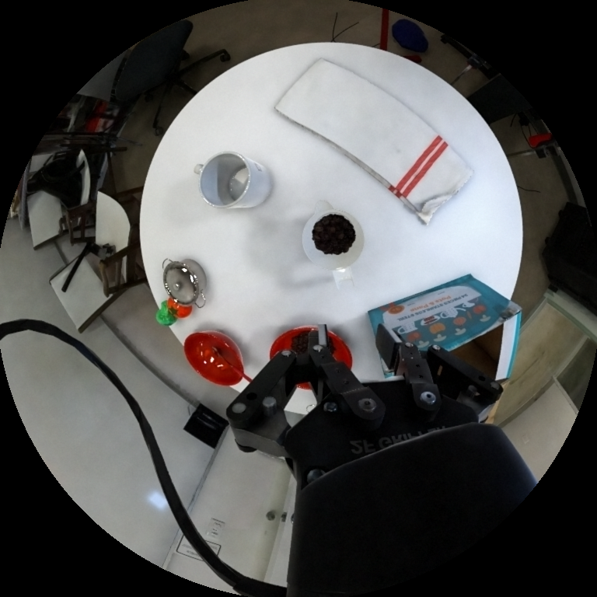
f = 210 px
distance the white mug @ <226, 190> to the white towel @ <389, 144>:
28.3 cm.
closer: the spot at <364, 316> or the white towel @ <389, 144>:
The white towel @ <389, 144>.
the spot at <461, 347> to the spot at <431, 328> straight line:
18.3 cm.
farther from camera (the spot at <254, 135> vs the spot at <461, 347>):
The spot at <461, 347>.
